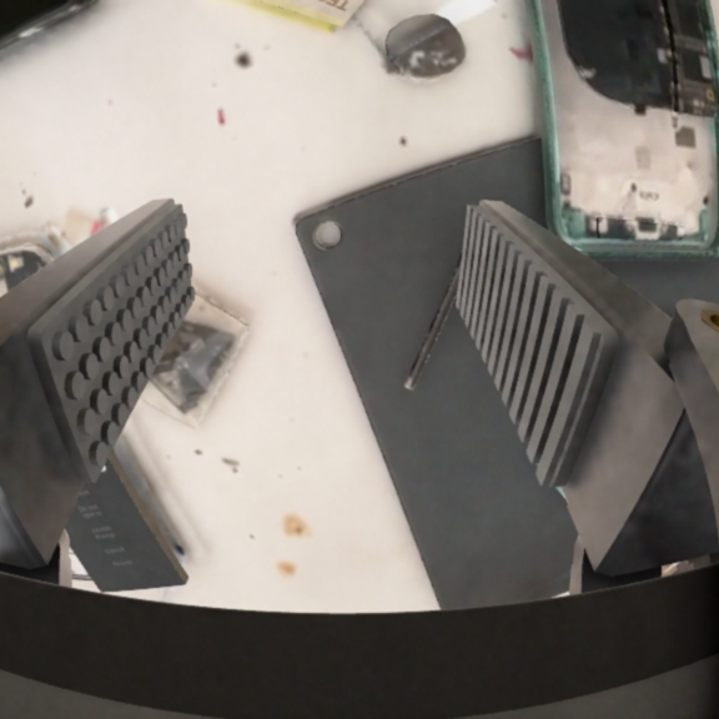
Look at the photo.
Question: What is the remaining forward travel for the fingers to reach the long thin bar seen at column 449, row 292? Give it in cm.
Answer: About 4.1 centimetres

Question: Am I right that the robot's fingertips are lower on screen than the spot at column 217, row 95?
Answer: Yes

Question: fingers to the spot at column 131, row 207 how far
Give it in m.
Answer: About 0.087 metres

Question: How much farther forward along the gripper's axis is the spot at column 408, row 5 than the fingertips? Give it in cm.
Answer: About 6.7 centimetres

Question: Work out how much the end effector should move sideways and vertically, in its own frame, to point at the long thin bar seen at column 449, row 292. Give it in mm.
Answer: Right 38 millimetres, down 27 millimetres

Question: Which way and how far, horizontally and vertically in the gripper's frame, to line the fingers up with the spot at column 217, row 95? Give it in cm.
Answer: Left 3.5 centimetres, up 3.2 centimetres

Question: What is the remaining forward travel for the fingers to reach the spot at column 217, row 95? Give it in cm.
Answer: About 6.4 centimetres

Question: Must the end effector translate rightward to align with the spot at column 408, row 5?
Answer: Yes

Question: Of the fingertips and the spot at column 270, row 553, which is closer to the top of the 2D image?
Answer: The fingertips

